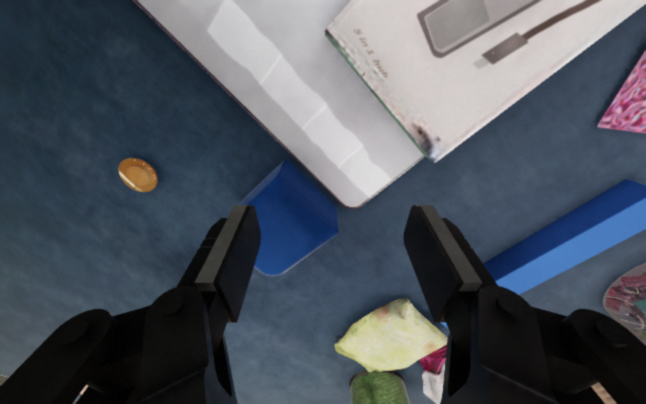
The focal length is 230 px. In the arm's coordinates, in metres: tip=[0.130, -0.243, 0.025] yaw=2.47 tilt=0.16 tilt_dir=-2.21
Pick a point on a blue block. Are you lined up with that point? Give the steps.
Blue block: at (302, 228)
Going straight down, the gripper lands at: (328, 156)
Gap right in the image ≈ -0.018 m
Gap up in the image ≈ -0.034 m
Image right, in the arm's axes = (cos(yaw), sin(yaw)) = (cos(2.47), sin(2.47)) = (-0.783, 0.622)
Image up, in the arm's axes = (-sin(yaw), cos(yaw)) = (-0.622, -0.783)
Move = gap right · image right + gap up · image up = -0.018 · (-0.783, 0.622) + (-0.034) · (-0.622, -0.783) = (0.035, 0.015) m
Target = tip + move = (0.130, -0.243) + (0.035, 0.015) = (0.165, -0.228) m
Distance to move = √(0.035² + 0.015²) = 0.038 m
Lined up (within 0.02 m)? 0.038 ≥ 0.02, so no
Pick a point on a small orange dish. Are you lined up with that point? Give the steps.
Small orange dish: at (134, 178)
Going straight down, the gripper lands at: (328, 156)
Gap right in the image ≈ -0.157 m
Gap up in the image ≈ -0.018 m
Image right, in the arm's axes = (cos(yaw), sin(yaw)) = (cos(2.47), sin(2.47)) = (-0.783, 0.622)
Image up, in the arm's axes = (-sin(yaw), cos(yaw)) = (-0.622, -0.783)
Move = gap right · image right + gap up · image up = -0.157 · (-0.783, 0.622) + (-0.018) · (-0.622, -0.783) = (0.134, -0.084) m
Target = tip + move = (0.130, -0.243) + (0.134, -0.084) = (0.264, -0.327) m
Distance to move = √(0.134² + (-0.084)²) = 0.158 m
Lined up (within 0.02 m)? 0.158 ≥ 0.02, so no
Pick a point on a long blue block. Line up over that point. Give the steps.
Long blue block: at (604, 227)
Going straight down, the gripper lands at: (328, 156)
Gap right in the image ≈ 0.229 m
Gap up in the image ≈ -0.054 m
Image right, in the arm's axes = (cos(yaw), sin(yaw)) = (cos(2.47), sin(2.47)) = (-0.783, 0.622)
Image up, in the arm's axes = (-sin(yaw), cos(yaw)) = (-0.622, -0.783)
Move = gap right · image right + gap up · image up = 0.229 · (-0.783, 0.622) + (-0.054) · (-0.622, -0.783) = (-0.146, 0.185) m
Target = tip + move = (0.130, -0.243) + (-0.146, 0.185) = (-0.016, -0.058) m
Distance to move = √((-0.146)² + 0.185²) = 0.236 m
Lined up already (within 0.02 m)? 0.236 ≥ 0.02, so no
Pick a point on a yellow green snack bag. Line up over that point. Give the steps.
Yellow green snack bag: at (399, 326)
Going straight down, the gripper lands at: (328, 156)
Gap right in the image ≈ 0.075 m
Gap up in the image ≈ -0.172 m
Image right, in the arm's axes = (cos(yaw), sin(yaw)) = (cos(2.47), sin(2.47)) = (-0.783, 0.622)
Image up, in the arm's axes = (-sin(yaw), cos(yaw)) = (-0.622, -0.783)
Move = gap right · image right + gap up · image up = 0.075 · (-0.783, 0.622) + (-0.172) · (-0.622, -0.783) = (0.048, 0.181) m
Target = tip + move = (0.130, -0.243) + (0.048, 0.181) = (0.178, -0.062) m
Distance to move = √(0.048² + 0.181²) = 0.187 m
Lined up already (within 0.02 m)? 0.187 ≥ 0.02, so no
